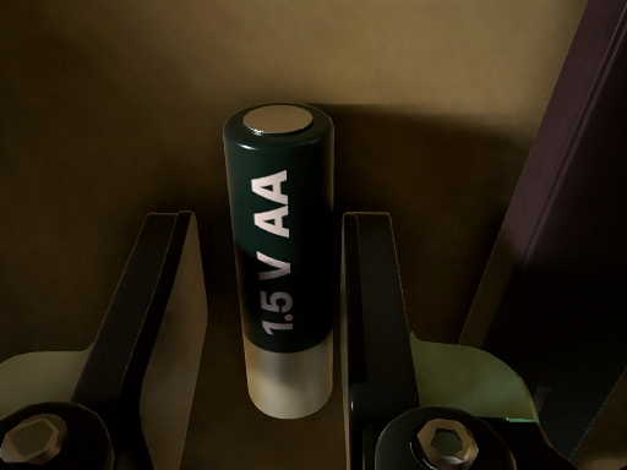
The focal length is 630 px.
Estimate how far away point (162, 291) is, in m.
0.07
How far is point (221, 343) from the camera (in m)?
0.11
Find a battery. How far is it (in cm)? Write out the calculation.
Pixel: (278, 354)
Endpoints: (235, 260), (332, 260)
Apparent span = 332 − 235 = 97 px
True span ≈ 1.4 cm
Distance = focal length × true span ÷ apparent span = 630 × 1.4 ÷ 97 = 9.1 cm
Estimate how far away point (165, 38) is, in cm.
8.1
